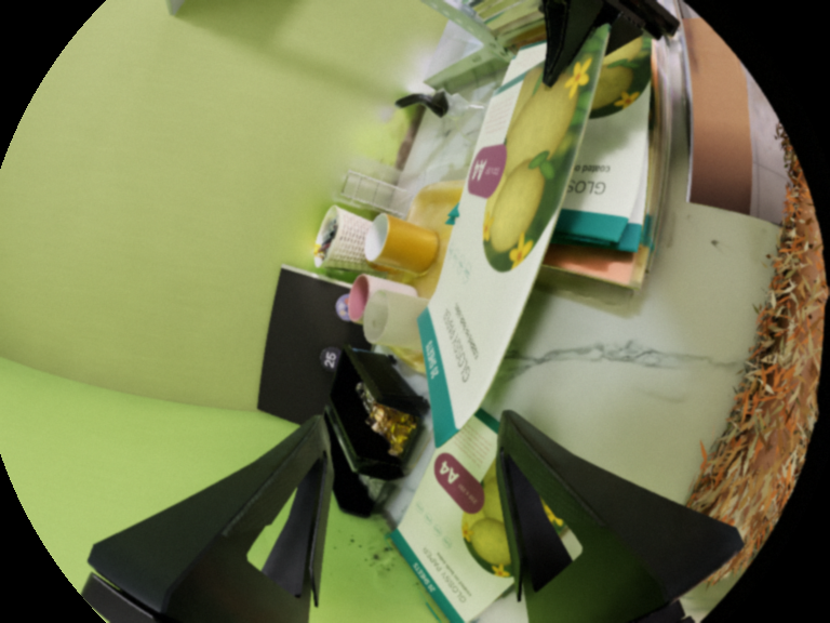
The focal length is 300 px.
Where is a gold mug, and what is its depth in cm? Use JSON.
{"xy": [392, 244], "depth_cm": 46.1}
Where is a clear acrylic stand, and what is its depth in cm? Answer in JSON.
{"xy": [391, 200], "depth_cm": 60.4}
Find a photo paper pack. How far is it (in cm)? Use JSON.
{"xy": [490, 303], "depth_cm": 21.5}
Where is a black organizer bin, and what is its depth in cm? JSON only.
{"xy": [374, 369], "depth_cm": 51.1}
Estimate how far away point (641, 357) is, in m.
0.221
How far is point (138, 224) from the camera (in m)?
0.423
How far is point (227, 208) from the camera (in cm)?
52.1
